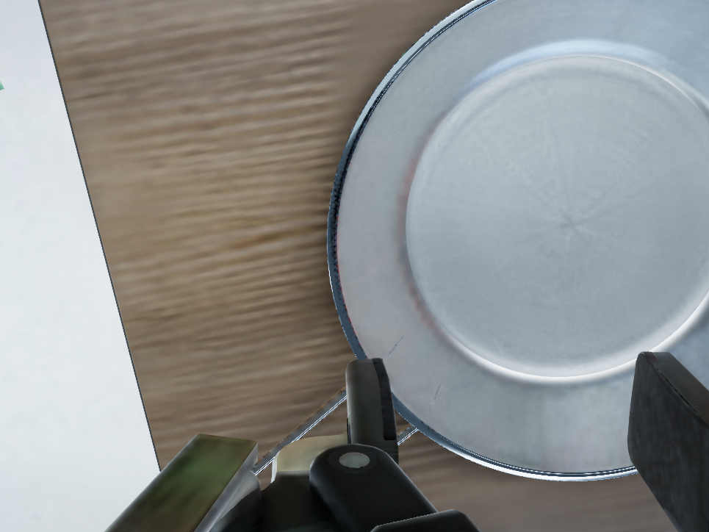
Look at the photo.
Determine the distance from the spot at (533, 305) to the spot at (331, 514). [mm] 157 millimetres
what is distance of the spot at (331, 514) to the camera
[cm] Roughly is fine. 11 centimetres
